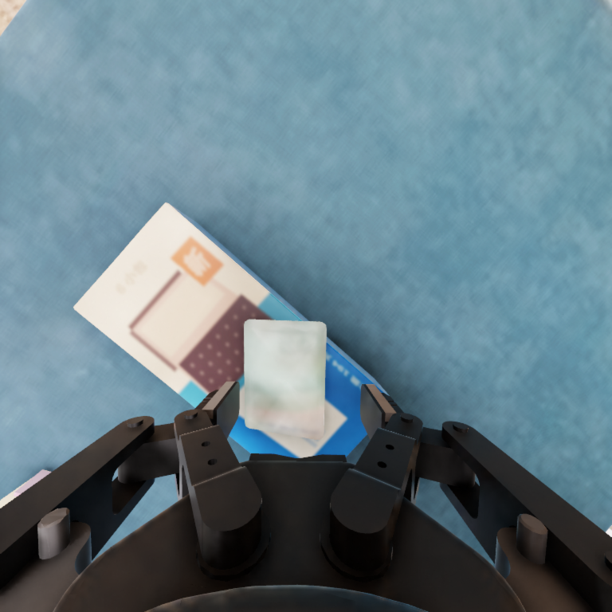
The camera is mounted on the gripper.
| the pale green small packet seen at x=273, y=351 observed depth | 16 centimetres. |
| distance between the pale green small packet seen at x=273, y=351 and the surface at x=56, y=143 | 25 centimetres. |
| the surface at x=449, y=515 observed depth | 23 centimetres. |
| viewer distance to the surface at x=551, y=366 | 23 centimetres. |
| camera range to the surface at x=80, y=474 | 7 centimetres. |
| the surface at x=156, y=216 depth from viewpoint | 16 centimetres. |
